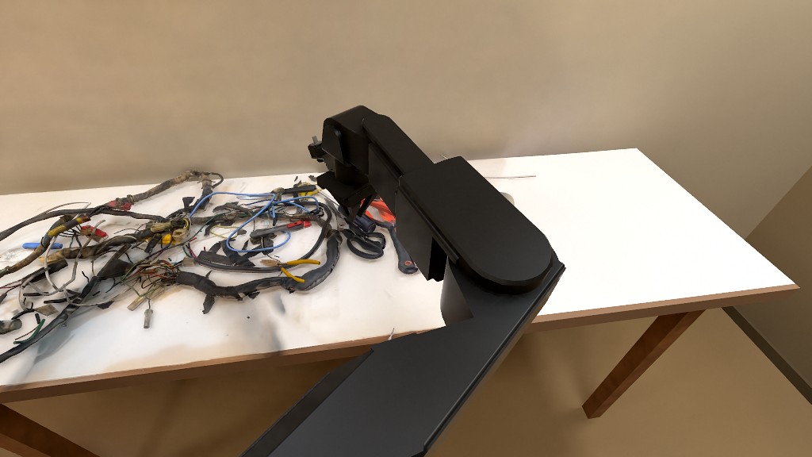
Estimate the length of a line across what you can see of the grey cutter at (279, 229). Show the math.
Real size ≈ 11.3 cm
Edge pixels: (250, 236), (303, 224)
Size in the image = √((303 - 250)² + (236 - 224)²) = 54 px
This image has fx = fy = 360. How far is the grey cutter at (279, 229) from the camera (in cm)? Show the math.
Depth = focal length × real size / size in the image = 360 × 11.3 / 54 = 75.3 cm
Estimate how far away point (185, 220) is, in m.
0.80
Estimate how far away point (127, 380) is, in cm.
57.6
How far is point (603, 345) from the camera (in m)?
1.50
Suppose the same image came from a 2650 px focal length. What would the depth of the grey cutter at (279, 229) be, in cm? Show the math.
Depth = focal length × real size / size in the image = 2650 × 11.3 / 54 = 554.5 cm
